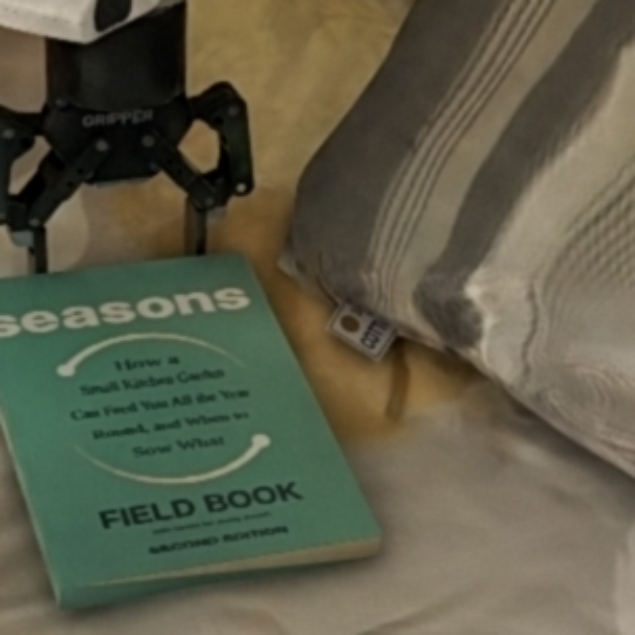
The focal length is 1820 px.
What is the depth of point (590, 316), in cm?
91.5
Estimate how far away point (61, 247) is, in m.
1.073
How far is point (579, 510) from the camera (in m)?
0.932
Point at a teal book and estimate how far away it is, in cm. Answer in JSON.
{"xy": [163, 393], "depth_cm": 95.2}
